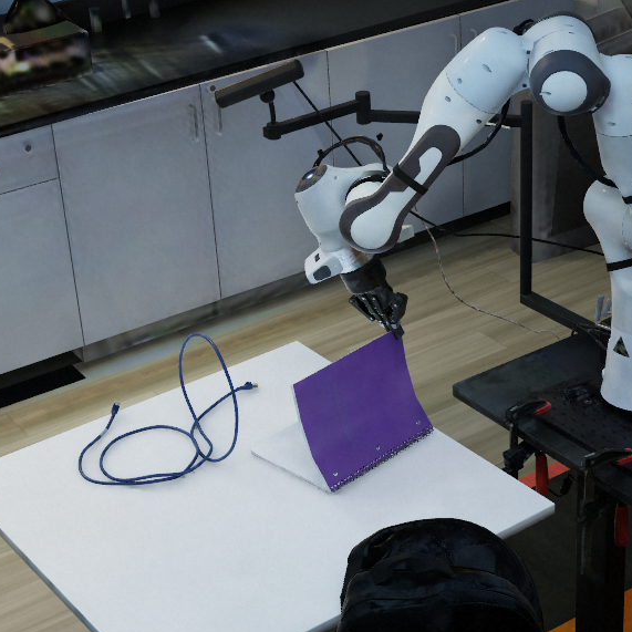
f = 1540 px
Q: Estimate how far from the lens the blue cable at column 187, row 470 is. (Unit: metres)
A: 2.72
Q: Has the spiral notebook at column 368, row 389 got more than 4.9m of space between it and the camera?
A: no
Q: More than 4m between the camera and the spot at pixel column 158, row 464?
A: no
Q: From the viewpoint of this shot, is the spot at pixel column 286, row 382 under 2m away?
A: no
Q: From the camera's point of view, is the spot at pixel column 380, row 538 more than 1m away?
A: yes
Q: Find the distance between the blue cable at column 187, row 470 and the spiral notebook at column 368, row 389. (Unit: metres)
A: 0.35
